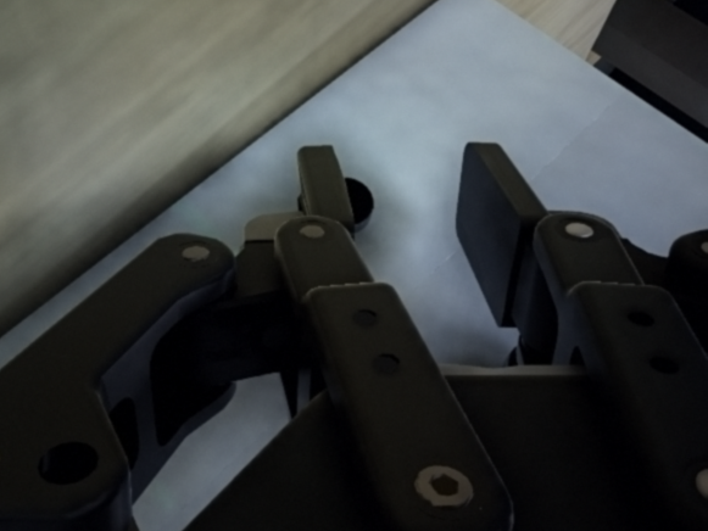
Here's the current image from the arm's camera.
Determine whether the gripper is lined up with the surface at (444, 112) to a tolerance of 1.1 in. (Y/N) Y
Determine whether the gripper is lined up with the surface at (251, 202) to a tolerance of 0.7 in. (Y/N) N
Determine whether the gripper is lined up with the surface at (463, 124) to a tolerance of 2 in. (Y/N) Y
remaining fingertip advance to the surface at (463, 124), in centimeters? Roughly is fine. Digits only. 3
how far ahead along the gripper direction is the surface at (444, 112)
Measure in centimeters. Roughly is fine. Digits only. 4
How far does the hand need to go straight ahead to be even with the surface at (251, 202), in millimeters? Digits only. 15
